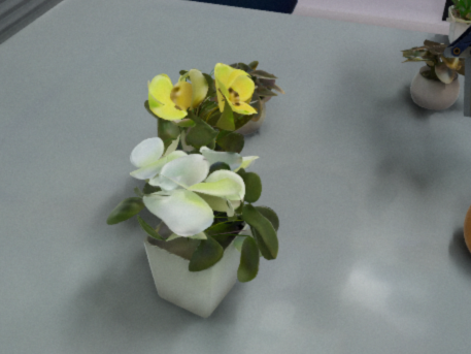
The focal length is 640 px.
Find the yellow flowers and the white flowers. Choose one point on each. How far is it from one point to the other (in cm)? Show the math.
Yellow flowers: pixel (182, 124), depth: about 56.2 cm
White flowers: pixel (182, 272), depth: about 52.4 cm
Difference in the image plane: about 12.5 cm
Depth difference = 56.2 - 52.4 = 3.8 cm
Straight-line distance = sqrt(difference in the image plane^2 + depth difference^2) = sqrt(12.5^2 + 3.8^2) = 13.1 cm
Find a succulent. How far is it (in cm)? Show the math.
Location: (436, 84)
Opposite edges: (427, 40), (446, 108)
Apparent span = sqrt((446 - 427)^2 + (108 - 40)^2) = 71 px
Physical span: about 8.9 cm
Distance from the camera = focal length * physical span / apparent span = 640 * 8.9 / 71 = 80.2 cm
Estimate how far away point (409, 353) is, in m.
0.521
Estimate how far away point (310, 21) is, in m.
1.053
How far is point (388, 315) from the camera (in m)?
0.553
